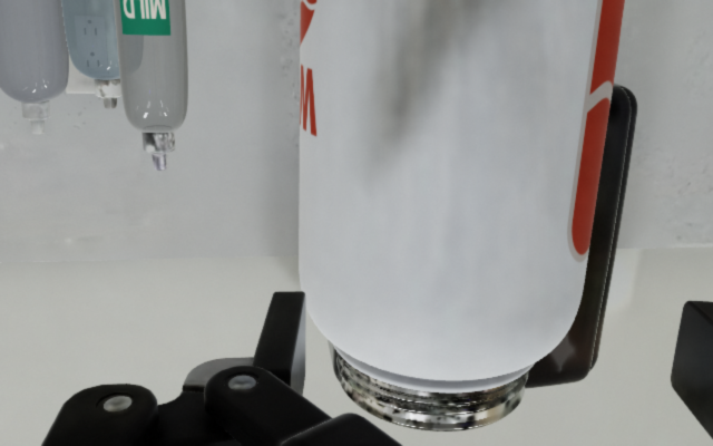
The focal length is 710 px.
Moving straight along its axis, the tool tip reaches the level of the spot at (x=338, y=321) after 2.6cm.
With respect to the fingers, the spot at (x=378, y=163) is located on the left.
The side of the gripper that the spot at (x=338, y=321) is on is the left.
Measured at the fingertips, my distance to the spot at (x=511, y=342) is 2.6cm.
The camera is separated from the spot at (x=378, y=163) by 18.0cm.
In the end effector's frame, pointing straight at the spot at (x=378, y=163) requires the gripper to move up.
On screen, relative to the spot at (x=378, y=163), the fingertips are lower.
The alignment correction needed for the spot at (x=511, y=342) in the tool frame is 1.2cm right and 1.7cm down.
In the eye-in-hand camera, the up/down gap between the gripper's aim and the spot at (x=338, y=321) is 1.6cm down.
